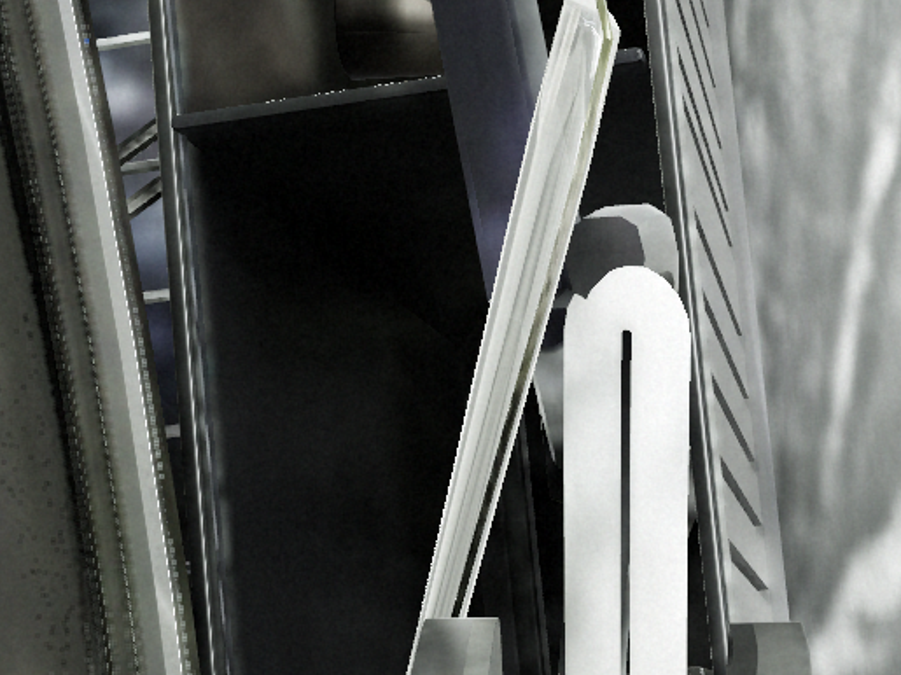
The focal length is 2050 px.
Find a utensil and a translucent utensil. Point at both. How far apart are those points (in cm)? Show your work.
Utensil: at (613, 383), depth ≈ 18.9 cm
Translucent utensil: at (494, 413), depth ≈ 19.3 cm
Offset in the image plane ≈ 1.2 cm
Depth offset = 19.3 - 18.9 = 0.4 cm
Total distance = sqrt(offset in the image plane^2 + depth offset^2) = sqrt(1.2^2 + 0.4^2) = 1.3 cm
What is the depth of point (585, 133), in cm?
17.3
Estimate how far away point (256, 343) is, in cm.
26.0
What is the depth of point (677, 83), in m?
0.24
